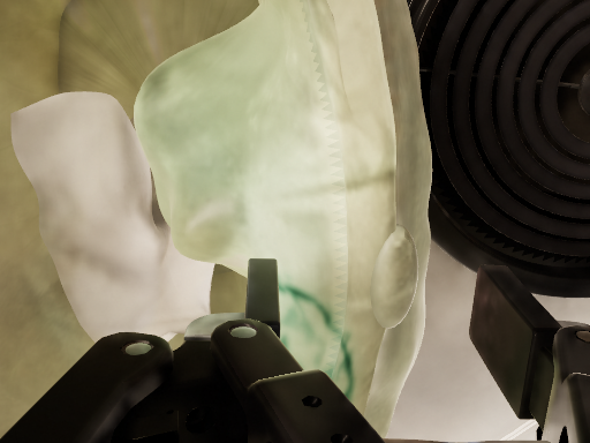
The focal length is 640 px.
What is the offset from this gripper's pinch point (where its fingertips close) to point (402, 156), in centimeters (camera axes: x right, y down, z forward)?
(1.2, -3.8, 2.7)

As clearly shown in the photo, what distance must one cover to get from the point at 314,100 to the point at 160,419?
9.3 centimetres

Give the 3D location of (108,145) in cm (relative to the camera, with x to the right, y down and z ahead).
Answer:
(-7.2, -2.9, 24.8)

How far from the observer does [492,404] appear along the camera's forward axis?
429 millimetres

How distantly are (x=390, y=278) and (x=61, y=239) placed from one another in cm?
12.9

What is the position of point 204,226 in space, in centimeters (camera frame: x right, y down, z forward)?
(-2.8, 0.2, 19.6)

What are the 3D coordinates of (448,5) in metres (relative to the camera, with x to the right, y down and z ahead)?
(0.085, -0.119, 0.354)

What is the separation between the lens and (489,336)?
0.155m

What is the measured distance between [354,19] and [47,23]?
21.8cm

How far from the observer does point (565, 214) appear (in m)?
0.372

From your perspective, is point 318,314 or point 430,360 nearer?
point 318,314

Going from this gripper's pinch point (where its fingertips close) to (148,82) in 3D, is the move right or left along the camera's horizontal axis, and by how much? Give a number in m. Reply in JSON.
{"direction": "left", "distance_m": 0.071}

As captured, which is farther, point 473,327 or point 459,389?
point 459,389

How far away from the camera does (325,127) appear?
0.171m

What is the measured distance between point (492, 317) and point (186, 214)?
95 millimetres

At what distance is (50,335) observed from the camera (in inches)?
12.32

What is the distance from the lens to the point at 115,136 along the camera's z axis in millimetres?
249

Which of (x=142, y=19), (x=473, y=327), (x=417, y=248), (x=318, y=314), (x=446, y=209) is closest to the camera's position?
(x=473, y=327)

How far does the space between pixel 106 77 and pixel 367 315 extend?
0.235 metres

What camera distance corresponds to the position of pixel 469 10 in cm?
33.7

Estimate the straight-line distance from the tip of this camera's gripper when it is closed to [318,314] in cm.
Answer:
3.0

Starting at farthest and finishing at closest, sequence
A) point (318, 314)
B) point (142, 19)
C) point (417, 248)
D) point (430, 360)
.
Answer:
1. point (430, 360)
2. point (142, 19)
3. point (417, 248)
4. point (318, 314)

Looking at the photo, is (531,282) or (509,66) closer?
(509,66)

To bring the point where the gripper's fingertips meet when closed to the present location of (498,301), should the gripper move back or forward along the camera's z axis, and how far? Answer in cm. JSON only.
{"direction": "back", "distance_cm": 1.9}

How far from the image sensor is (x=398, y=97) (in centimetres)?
18.8

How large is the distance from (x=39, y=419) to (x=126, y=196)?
0.178m

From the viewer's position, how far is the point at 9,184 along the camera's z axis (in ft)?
1.021
